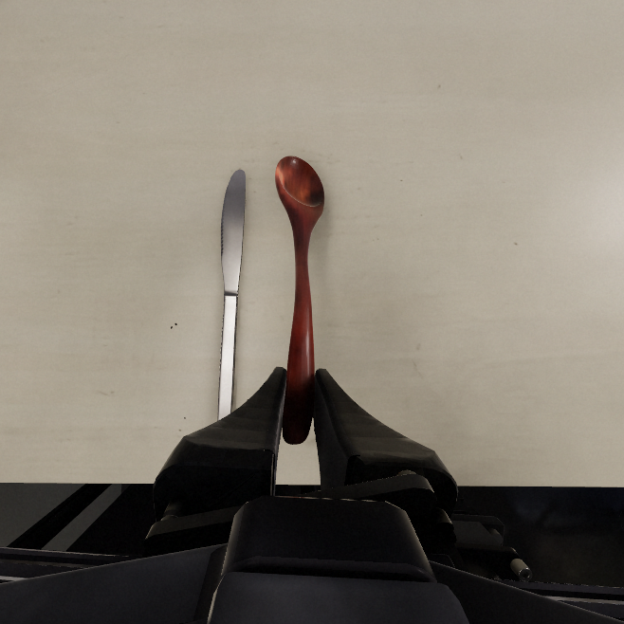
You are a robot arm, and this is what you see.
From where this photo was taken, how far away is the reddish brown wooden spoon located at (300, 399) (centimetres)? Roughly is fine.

10 cm

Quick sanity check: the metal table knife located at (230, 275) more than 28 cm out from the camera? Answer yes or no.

no

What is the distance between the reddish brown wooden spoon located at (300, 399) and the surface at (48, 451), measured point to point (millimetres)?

236 mm

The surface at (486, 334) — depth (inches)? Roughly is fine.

8 in

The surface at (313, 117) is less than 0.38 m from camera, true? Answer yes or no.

yes

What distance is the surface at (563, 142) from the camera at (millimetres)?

221 mm

